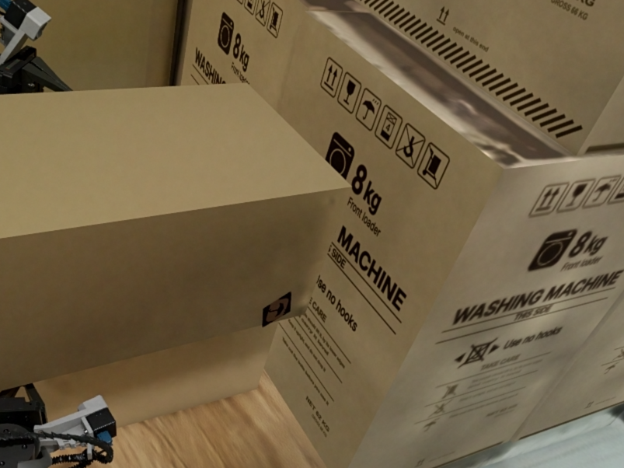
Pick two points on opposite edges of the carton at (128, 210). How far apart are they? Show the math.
True size: about 34.8 cm
Endpoints: (99, 90), (163, 349)
Apparent size = sqrt((163 - 99)^2 + (349 - 90)^2) = 267 px
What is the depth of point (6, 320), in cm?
70.9
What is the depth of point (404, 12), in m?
1.410
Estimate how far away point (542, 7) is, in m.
1.132
